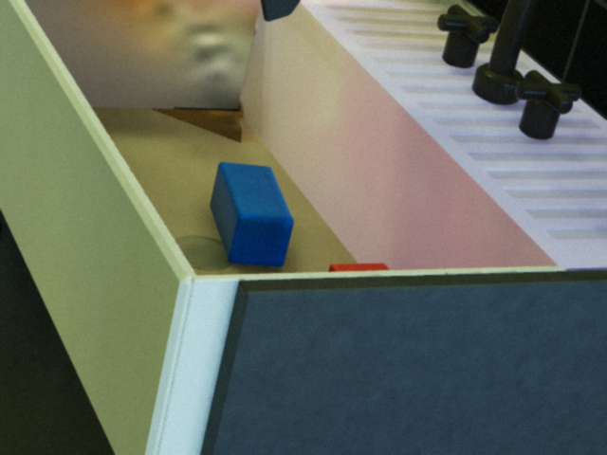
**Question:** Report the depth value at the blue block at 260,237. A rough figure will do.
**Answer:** I'd say 76 centimetres.

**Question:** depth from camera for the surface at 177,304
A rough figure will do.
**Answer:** It's roughly 57 centimetres from the lens.

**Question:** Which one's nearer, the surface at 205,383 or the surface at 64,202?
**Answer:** That's the surface at 205,383.

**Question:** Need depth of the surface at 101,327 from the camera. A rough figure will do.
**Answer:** The surface at 101,327 sits about 65 centimetres away.

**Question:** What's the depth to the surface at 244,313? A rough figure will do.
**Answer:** Estimated at 57 centimetres.

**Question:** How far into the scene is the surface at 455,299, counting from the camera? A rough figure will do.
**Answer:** It's 60 centimetres away.

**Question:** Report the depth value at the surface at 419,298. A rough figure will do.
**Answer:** The camera is 60 centimetres from the surface at 419,298.

